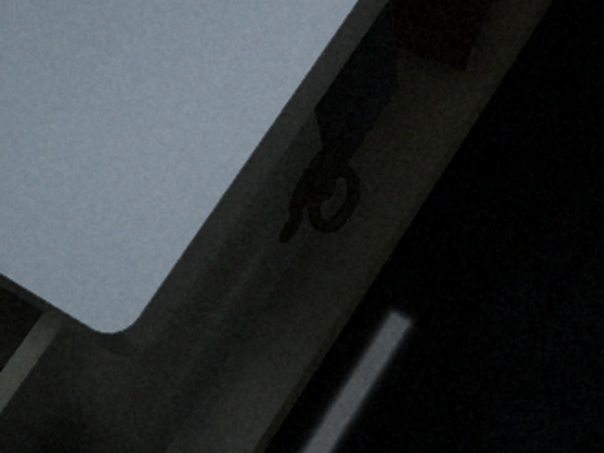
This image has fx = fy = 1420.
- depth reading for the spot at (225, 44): 63.6 cm
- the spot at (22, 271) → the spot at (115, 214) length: 4.5 cm
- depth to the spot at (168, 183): 61.5 cm
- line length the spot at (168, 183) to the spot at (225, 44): 7.0 cm
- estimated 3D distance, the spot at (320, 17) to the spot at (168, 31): 6.8 cm
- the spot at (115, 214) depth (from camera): 61.2 cm
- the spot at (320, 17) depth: 63.7 cm
